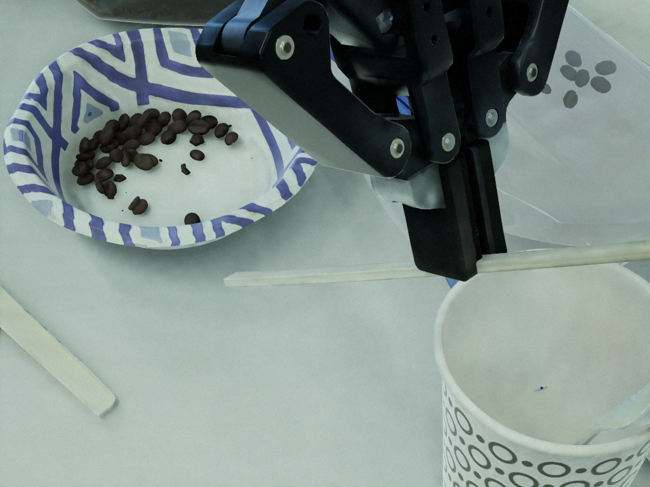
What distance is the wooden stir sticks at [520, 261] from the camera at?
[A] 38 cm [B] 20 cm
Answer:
A
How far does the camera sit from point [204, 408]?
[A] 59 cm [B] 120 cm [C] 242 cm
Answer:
A
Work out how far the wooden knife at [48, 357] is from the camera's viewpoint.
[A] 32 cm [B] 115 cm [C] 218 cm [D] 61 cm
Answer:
D
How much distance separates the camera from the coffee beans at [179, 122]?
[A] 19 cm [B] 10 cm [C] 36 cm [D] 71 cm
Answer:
D
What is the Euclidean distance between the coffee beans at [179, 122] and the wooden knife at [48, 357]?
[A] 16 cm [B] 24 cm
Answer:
A
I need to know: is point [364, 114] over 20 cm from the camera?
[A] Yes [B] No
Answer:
A
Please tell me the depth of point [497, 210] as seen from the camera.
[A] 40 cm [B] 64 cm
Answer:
A
